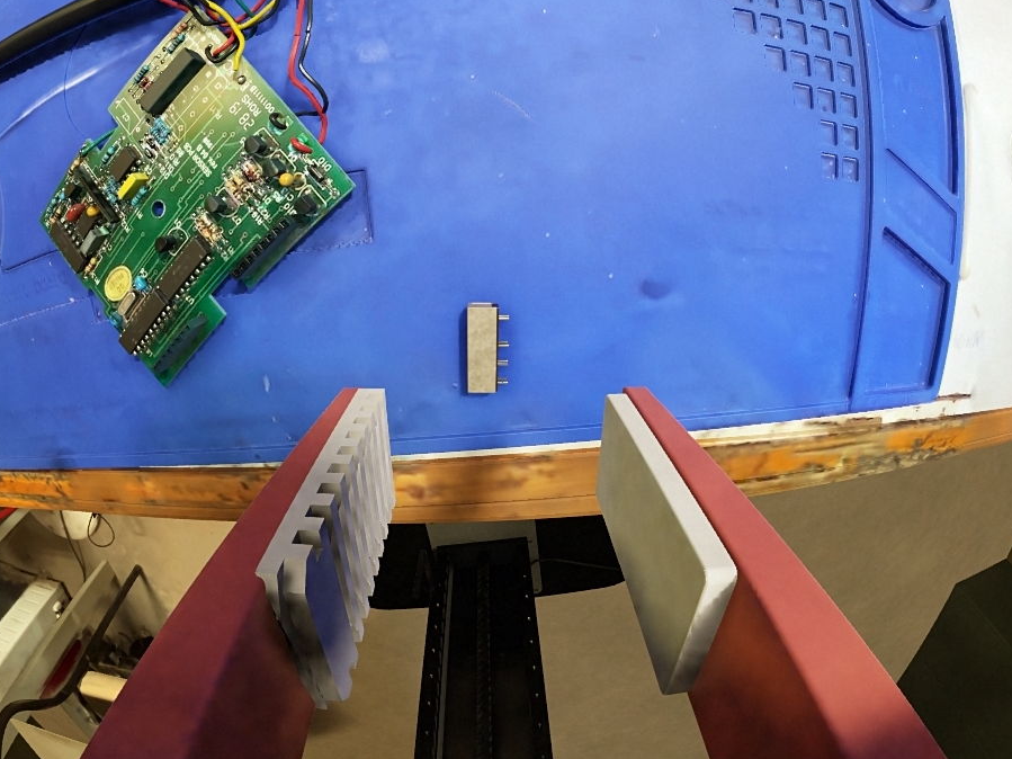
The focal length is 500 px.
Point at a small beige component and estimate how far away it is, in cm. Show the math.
Location: (481, 380)
Endpoints: (487, 303), (487, 393)
Apparent span = 393 - 303 = 90 px
Physical span: about 2.3 cm
Depth = focal length * physical span / apparent span = 500 * 2.3 / 90 = 12.8 cm
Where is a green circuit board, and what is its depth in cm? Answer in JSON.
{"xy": [184, 134], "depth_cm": 10.2}
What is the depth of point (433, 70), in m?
0.104
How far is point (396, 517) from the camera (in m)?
0.153
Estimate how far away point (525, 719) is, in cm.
48.9
